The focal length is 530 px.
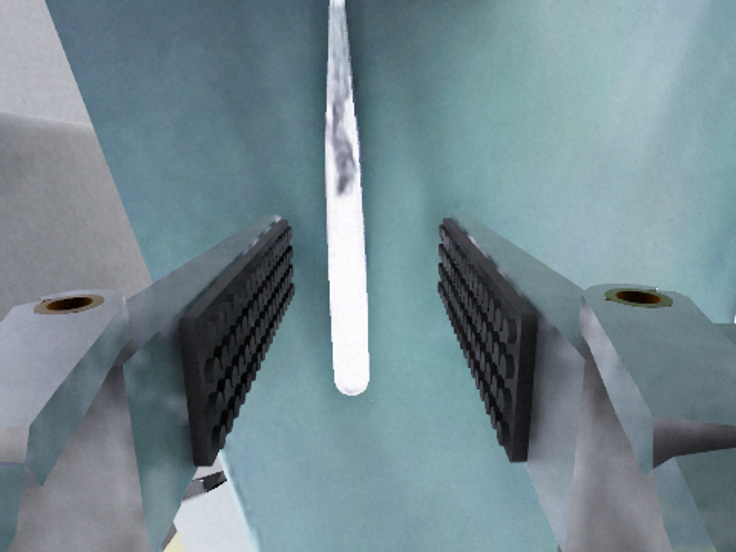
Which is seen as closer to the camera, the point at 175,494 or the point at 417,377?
the point at 175,494

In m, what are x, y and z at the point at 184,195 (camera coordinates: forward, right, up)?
(0.155, -0.053, 0.023)

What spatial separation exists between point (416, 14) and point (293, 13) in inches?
1.31

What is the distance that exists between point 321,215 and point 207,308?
0.299ft

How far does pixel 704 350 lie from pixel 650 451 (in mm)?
13

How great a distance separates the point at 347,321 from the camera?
0.158m

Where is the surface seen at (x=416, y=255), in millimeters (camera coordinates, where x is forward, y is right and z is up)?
(158, 14, 6)

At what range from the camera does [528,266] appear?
0.268ft

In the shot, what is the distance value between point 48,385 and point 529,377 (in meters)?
0.050

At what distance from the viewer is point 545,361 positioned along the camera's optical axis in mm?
60

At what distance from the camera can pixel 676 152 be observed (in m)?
0.151

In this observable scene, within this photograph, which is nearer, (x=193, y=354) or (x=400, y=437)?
(x=193, y=354)

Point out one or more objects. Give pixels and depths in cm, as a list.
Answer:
- tweezers [339,147]: 14.4 cm

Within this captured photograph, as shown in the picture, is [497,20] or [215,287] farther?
[497,20]

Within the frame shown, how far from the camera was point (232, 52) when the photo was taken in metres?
0.148

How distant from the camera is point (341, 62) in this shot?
0.138m

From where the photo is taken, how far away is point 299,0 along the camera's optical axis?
0.475 feet

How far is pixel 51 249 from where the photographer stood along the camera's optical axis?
26.1 cm
